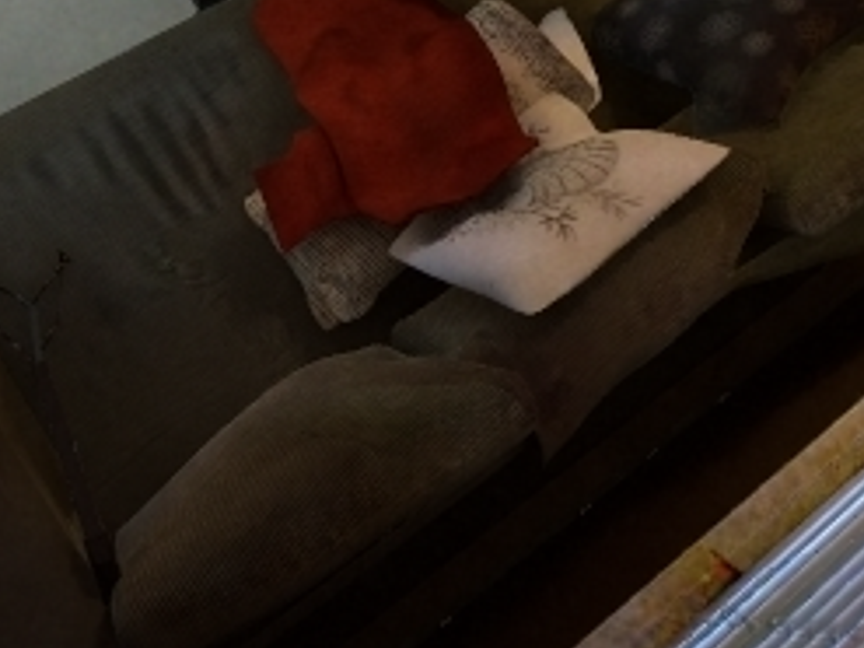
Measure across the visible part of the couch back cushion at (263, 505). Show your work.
Actual size ≈ 52.5 cm
Opposite edges: (112, 610), (471, 363)
Apparent size = sqrt((471 - 112)^2 + (610 - 363)^2) = 436 px
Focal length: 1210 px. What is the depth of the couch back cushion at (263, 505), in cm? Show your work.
Depth = focal length * actual size / apparent size = 1210 * 52.5 / 436 = 145.7 cm
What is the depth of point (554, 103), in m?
2.000
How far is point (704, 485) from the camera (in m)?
1.955
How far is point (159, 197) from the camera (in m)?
1.947
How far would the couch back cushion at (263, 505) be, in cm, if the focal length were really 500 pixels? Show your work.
Depth = focal length * actual size / apparent size = 500 * 52.5 / 436 = 60.2 cm
